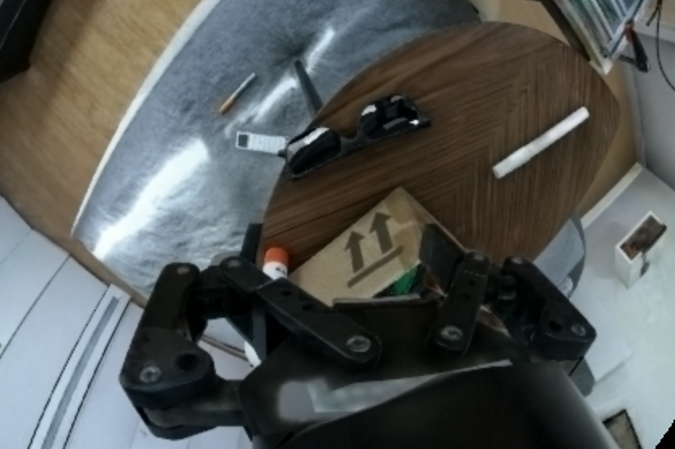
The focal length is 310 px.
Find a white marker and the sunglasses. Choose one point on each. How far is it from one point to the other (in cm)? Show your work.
White marker: pixel (542, 143), depth ≈ 25.7 cm
Sunglasses: pixel (390, 117), depth ≈ 25.1 cm
Offset in the image plane ≈ 18.6 cm
Depth offset = 25.7 - 25.1 = 0.6 cm
Total distance = √(offset in the image plane² + depth offset²) = √(18.6² + 0.6²) = 18.6 cm
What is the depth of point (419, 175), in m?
0.296
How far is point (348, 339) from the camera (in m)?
0.068
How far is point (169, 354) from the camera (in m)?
0.063
